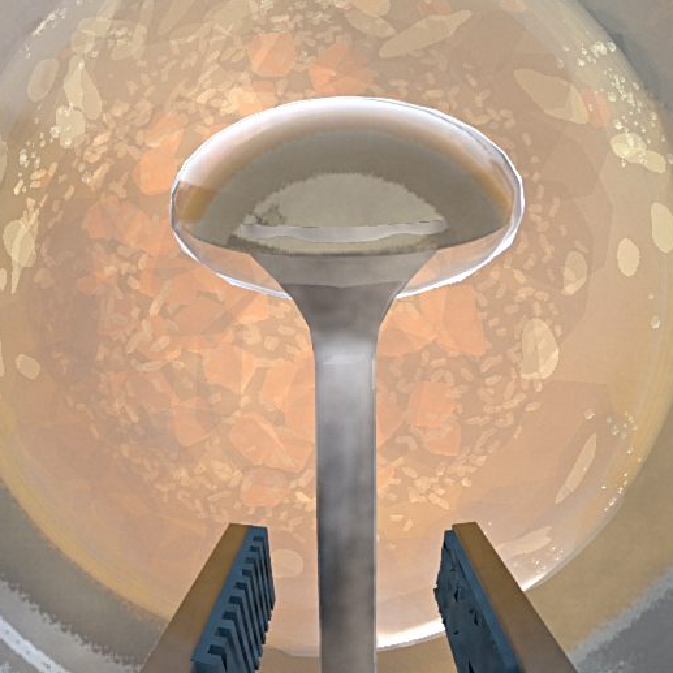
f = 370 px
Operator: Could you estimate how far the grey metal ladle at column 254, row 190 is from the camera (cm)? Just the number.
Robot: 6.3
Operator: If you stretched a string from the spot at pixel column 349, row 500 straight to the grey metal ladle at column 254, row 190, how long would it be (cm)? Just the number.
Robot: 6.2
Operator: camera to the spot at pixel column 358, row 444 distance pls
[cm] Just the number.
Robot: 7.0
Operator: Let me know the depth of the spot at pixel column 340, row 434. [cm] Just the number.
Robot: 7.0
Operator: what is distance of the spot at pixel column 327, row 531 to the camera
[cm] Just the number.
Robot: 6.8
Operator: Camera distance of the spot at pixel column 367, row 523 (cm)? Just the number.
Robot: 6.8
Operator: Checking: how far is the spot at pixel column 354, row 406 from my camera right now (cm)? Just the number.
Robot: 7.1
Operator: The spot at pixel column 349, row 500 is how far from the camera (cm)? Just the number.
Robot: 6.9
